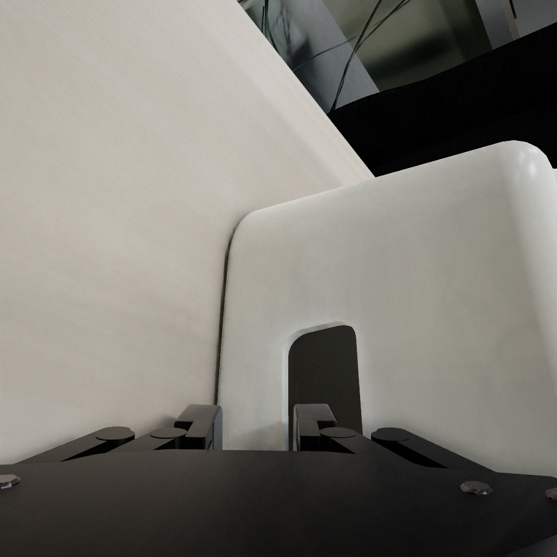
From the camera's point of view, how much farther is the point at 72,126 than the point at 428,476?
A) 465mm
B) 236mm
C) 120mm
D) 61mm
D)
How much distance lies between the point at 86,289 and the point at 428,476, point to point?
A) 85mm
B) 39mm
A)
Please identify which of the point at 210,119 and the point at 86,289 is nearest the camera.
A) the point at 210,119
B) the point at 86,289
B)
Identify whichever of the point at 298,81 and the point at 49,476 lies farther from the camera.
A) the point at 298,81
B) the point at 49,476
A)
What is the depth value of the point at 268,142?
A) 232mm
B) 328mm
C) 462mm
A)
